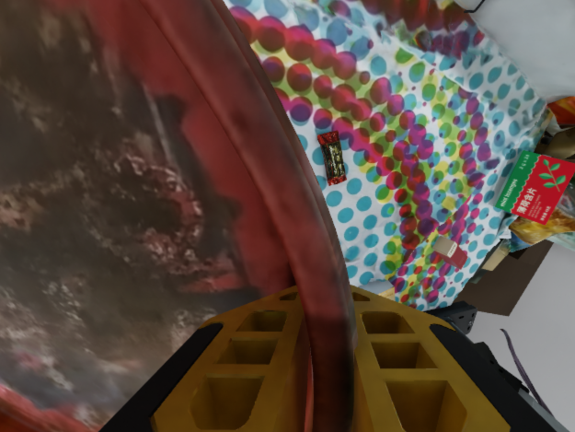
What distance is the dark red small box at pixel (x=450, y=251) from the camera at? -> 40.7 cm
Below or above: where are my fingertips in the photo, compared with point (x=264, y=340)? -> Above
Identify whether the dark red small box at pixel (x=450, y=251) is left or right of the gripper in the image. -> Right
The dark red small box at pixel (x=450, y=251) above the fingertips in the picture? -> Yes
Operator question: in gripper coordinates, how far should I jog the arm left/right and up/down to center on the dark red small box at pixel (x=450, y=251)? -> 22.0 cm to the right, 17.9 cm down
